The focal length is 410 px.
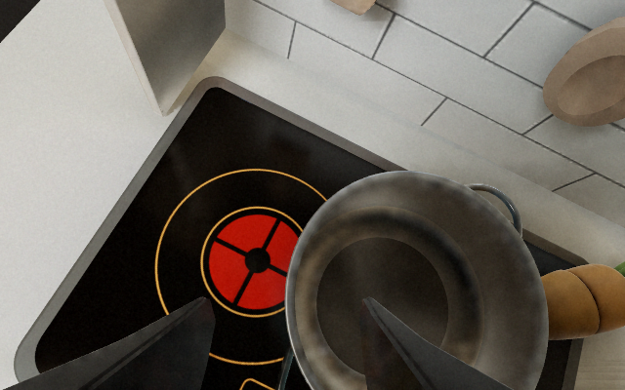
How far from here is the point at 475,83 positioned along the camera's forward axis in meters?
0.22

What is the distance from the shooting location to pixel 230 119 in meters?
0.25

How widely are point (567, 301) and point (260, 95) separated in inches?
8.27

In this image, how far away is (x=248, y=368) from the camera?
0.21 m

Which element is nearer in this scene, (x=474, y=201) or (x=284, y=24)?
(x=474, y=201)

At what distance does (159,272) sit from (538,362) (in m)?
0.19

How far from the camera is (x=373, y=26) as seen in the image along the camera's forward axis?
0.707 ft

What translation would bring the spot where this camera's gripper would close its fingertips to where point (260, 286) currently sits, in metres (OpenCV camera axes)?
(-0.021, 0.018, 0.106)

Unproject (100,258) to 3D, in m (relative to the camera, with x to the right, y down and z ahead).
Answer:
(-0.111, 0.033, 0.212)

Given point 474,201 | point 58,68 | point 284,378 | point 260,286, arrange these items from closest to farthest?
point 284,378 < point 474,201 < point 260,286 < point 58,68

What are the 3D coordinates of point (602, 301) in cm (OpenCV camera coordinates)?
(15.0, 5.5, 21.0)

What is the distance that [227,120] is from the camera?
9.71 inches

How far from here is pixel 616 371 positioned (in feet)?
0.80

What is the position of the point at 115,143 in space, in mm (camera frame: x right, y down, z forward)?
(-114, -30, 235)

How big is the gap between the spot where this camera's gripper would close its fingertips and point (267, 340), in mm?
109

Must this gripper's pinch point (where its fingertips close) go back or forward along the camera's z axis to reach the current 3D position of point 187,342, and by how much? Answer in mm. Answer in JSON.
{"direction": "back", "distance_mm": 22}

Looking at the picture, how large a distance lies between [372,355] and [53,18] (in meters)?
0.28

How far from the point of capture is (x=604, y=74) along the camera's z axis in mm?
161

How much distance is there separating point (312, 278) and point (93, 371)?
17.0 cm

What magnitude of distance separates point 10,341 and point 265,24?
219 mm

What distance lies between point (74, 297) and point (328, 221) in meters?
0.14

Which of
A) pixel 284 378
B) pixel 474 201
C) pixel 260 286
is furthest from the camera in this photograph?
pixel 260 286

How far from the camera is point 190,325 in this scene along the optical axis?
0.310 ft

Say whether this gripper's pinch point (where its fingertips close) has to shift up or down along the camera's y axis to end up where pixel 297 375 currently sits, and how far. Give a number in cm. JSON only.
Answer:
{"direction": "down", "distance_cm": 6.2}

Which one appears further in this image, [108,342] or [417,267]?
[417,267]

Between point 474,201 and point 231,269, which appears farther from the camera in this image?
point 231,269

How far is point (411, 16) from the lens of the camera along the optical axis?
19.9 centimetres
